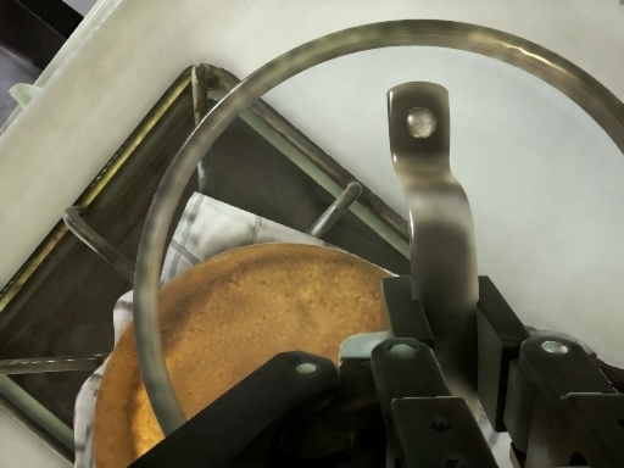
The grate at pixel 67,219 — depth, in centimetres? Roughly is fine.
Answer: Its depth is about 32 centimetres.
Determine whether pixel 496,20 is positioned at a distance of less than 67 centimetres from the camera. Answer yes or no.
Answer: Yes.
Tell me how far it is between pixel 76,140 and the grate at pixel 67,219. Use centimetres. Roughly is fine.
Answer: It comes to 6 centimetres.
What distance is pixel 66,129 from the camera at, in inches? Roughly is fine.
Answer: Roughly 14 inches from the viewpoint.
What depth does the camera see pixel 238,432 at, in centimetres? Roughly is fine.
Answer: Its depth is about 10 centimetres.
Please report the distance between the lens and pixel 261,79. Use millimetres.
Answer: Around 186 millimetres.
